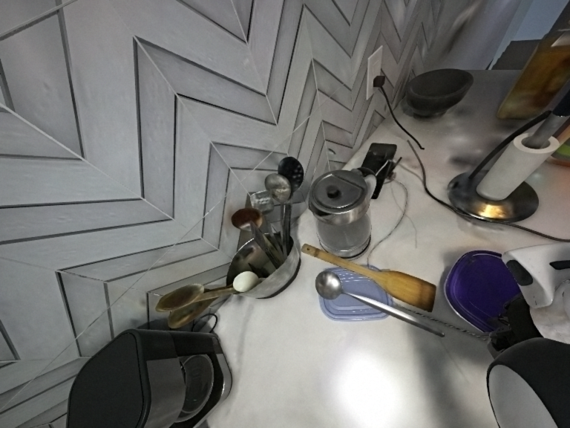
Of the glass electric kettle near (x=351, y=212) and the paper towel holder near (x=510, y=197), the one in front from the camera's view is the glass electric kettle.
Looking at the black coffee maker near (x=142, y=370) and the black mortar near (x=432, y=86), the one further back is the black mortar.
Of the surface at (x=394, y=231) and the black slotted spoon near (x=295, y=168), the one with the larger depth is the surface at (x=394, y=231).
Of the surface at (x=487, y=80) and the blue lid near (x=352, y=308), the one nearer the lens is the blue lid near (x=352, y=308).
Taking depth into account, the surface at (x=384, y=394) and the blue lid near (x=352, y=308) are 0.171 m apart.
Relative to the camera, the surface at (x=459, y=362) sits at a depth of 0.375 m.
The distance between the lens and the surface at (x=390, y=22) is 0.553 m.
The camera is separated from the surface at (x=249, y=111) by 0.367 m.
